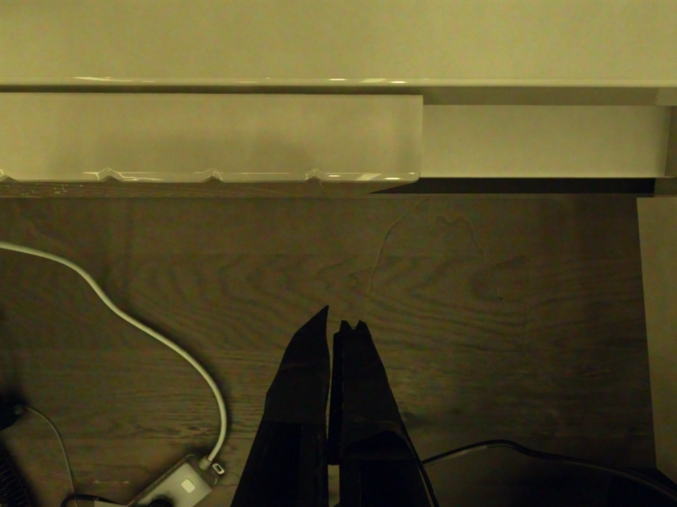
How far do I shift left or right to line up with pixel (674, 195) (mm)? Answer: 305 to the right
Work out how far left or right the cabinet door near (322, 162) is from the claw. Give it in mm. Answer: 2 to the left
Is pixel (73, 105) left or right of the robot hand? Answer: left
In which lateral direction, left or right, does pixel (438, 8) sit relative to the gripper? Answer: right
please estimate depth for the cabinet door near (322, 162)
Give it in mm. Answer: 80
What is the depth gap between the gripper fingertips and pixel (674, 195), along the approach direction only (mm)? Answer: 251
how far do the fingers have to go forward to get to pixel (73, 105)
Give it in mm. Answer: 15
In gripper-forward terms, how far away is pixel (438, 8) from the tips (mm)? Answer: 24
